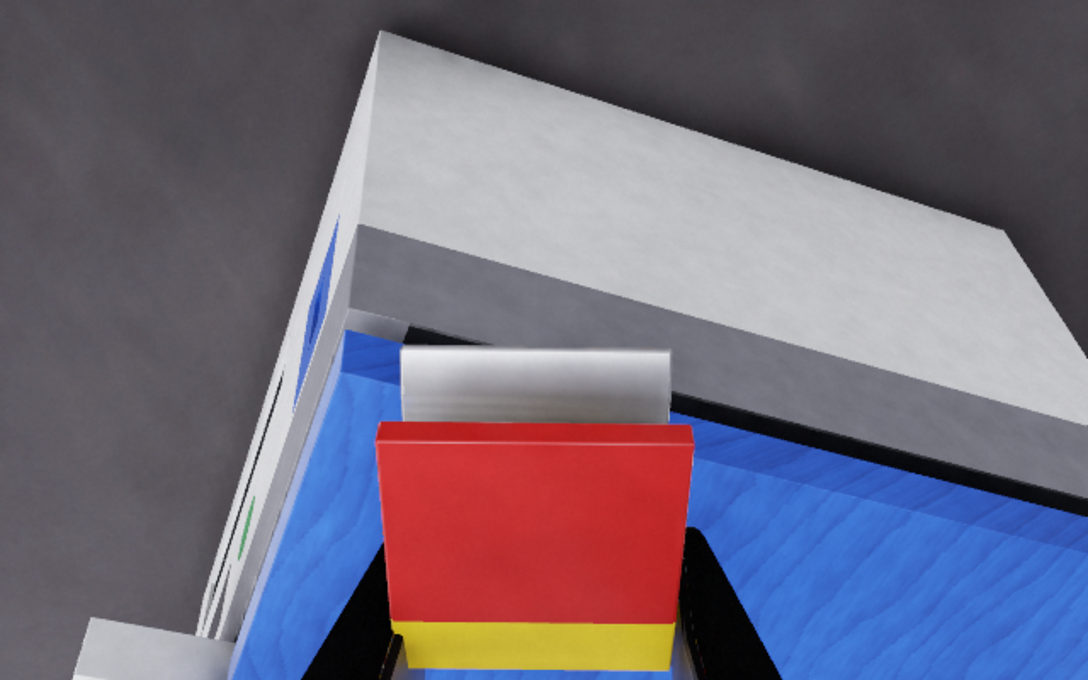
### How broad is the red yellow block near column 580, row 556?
26 mm.

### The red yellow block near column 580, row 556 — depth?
105 mm.

